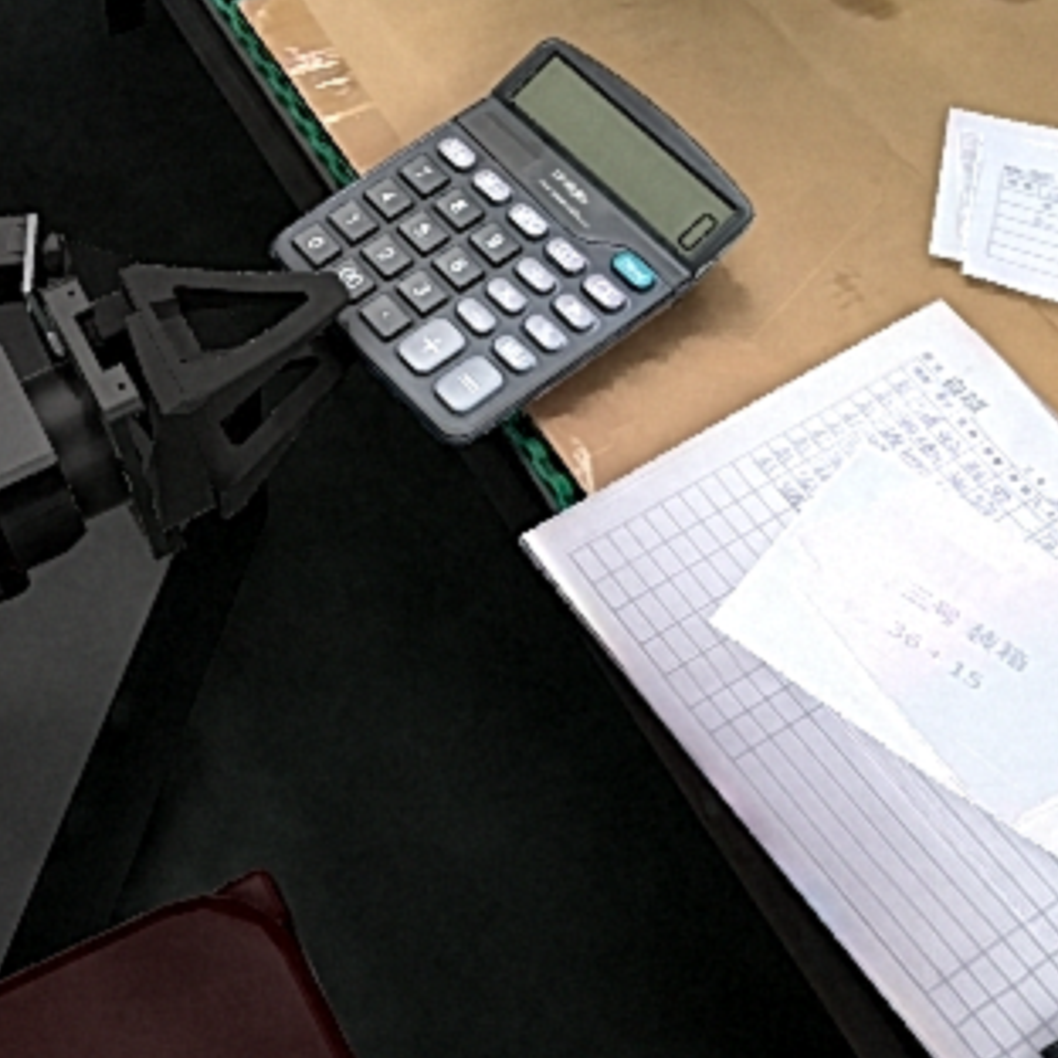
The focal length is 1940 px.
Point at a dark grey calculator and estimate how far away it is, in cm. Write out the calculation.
Pixel: (523, 201)
Endpoints: (356, 354), (677, 122)
Size in pixels = sqrt((677 - 356)^2 + (354 - 122)^2) = 396 px
Actual size ≈ 15.2 cm
Distance = focal length * actual size / size in pixels = 1940 * 15.2 / 396 = 74.5 cm
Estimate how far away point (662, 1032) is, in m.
1.343
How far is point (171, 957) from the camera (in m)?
0.909
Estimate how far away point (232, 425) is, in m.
1.353
